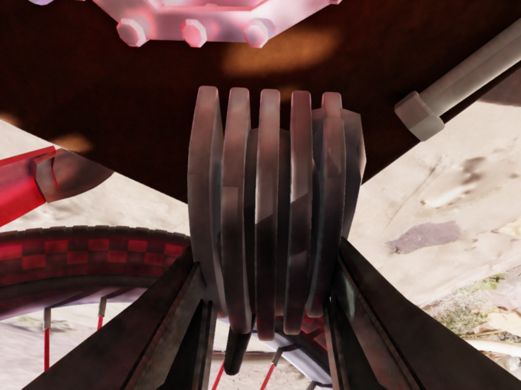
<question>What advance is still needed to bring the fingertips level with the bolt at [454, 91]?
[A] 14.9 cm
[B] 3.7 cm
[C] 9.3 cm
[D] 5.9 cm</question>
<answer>[B]</answer>
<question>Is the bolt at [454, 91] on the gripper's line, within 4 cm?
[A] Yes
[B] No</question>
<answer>[B]</answer>
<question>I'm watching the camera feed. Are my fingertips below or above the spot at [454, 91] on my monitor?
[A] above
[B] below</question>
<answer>[B]</answer>
